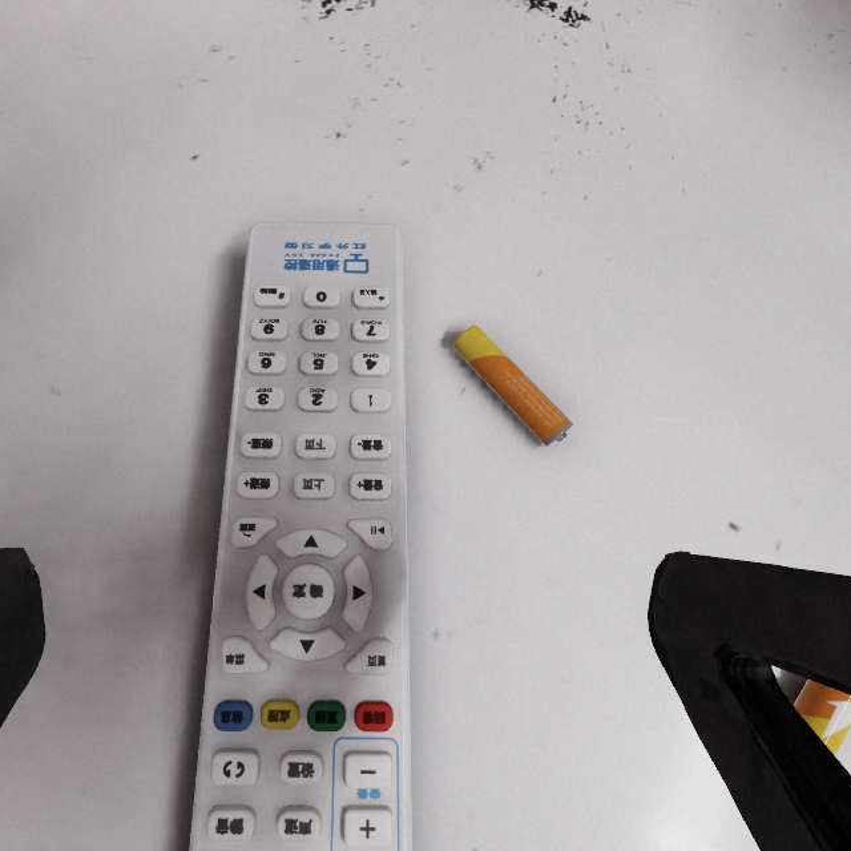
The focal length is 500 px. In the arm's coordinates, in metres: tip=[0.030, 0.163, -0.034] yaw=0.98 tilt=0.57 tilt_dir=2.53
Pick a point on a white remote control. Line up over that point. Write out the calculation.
White remote control: at (339, 717)
Spot straight below the gripper: (348, 601)
Gap right in the image ≈ -0.002 m
Gap up in the image ≈ -0.026 m
Image right, in the arm's axes = (cos(yaw), sin(yaw)) = (cos(0.98), sin(0.98)) = (0.557, 0.830)
Image up, in the arm's axes = (-sin(yaw), cos(yaw)) = (-0.830, 0.557)
Move = gap right × image right + gap up × image up = -0.002 × (0.557, 0.830) + (-0.026) × (-0.830, 0.557) = (0.020, -0.016) m
Goal = tip + move = (0.030, 0.163) + (0.020, -0.016) = (0.050, 0.147) m
Length of the move = √(0.020² + (-0.016)²) = 0.026 m
Lined up before the move (within 0.02 m)? 0.026 ≥ 0.02, so no
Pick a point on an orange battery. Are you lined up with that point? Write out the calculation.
Orange battery: at (552, 426)
Spot straight below the gripper: (348, 601)
Gap right in the image ≈ 0.059 m
Gap up in the image ≈ 0.048 m
Image right, in the arm's axes = (cos(yaw), sin(yaw)) = (cos(0.98), sin(0.98)) = (0.557, 0.830)
Image up, in the arm's axes = (-sin(yaw), cos(yaw)) = (-0.830, 0.557)
Move = gap right × image right + gap up × image up = 0.059 × (0.557, 0.830) + 0.048 × (-0.830, 0.557) = (-0.007, 0.076) m
Goal = tip + move = (0.030, 0.163) + (-0.007, 0.076) = (0.023, 0.239) m
Length of the move = √((-0.007)² + 0.076²) = 0.076 m
Lined up (within 0.02 m)? 0.076 ≥ 0.02, so no
